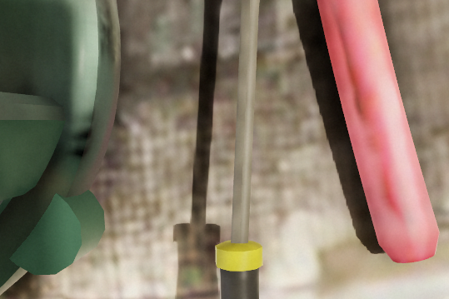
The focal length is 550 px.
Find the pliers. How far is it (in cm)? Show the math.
Pixel: (347, 2)
Edges: (342, 108), (399, 93)
Apparent size = sqrt((399 - 342)^2 + (108 - 93)^2) = 59 px
Physical size: about 1.0 cm
Distance = focal length * physical size / apparent size = 550 * 1.0 / 59 = 9.3 cm
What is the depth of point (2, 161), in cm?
7.8
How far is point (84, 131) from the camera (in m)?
0.097
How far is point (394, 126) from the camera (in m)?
0.096
